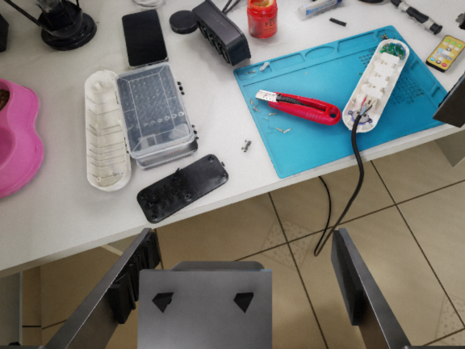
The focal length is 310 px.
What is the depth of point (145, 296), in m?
0.062
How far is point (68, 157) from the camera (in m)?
0.482
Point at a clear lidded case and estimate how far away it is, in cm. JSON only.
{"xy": [157, 122], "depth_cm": 44.2}
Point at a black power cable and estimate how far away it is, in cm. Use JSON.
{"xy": [356, 123], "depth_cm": 46.7}
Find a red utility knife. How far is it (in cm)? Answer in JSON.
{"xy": [295, 105], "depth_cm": 49.2}
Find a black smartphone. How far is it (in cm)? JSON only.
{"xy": [139, 44], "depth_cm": 57.9}
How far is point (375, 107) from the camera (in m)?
0.506
